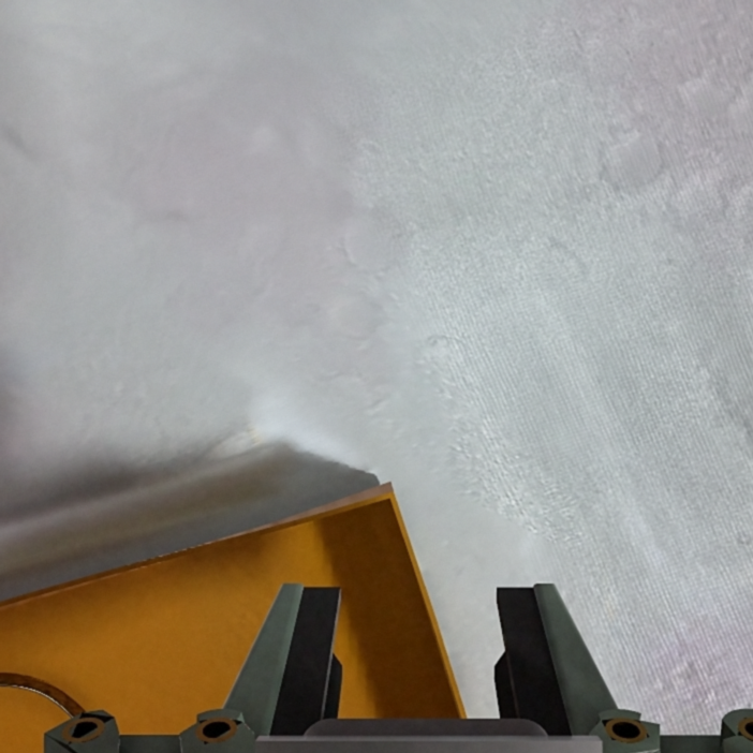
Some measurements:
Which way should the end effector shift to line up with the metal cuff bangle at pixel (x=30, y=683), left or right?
left
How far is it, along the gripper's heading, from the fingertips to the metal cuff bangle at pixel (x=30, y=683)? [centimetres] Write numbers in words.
nine centimetres
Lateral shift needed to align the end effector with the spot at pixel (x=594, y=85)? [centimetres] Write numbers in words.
right: seven centimetres
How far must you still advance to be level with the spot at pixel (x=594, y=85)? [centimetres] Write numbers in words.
twenty-one centimetres
